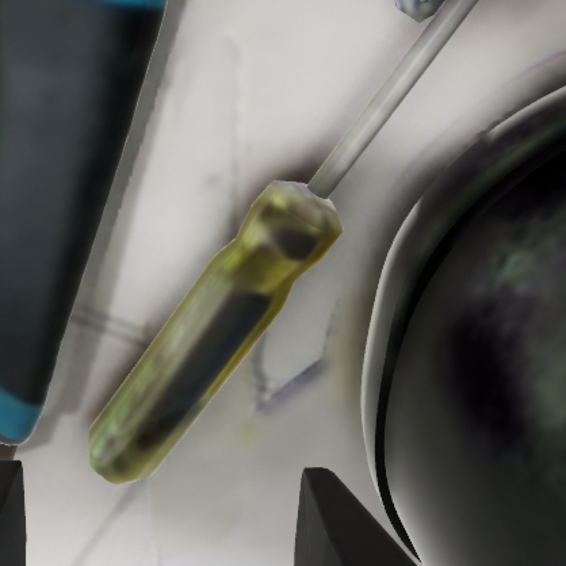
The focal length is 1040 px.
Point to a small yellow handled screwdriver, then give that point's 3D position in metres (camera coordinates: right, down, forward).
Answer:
(119, 433), at (-0.039, 0.036, 0.251)

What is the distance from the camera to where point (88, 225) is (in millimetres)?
216

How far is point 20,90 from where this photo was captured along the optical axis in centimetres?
19.3

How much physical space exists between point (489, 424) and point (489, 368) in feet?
0.035

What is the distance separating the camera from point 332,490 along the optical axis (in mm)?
109

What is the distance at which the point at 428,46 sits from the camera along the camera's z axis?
0.214m

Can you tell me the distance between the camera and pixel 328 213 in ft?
0.755

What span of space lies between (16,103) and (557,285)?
110mm

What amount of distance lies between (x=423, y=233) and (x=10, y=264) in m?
0.090

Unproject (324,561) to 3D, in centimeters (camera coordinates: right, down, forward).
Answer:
(0.4, 2.6, 10.1)

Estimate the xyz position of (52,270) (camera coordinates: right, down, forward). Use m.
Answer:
(-0.049, -0.003, 0.220)

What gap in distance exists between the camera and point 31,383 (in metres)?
0.235

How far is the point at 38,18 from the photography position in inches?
7.27

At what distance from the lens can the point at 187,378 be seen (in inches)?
9.54

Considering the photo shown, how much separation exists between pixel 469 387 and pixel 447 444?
1.4 cm
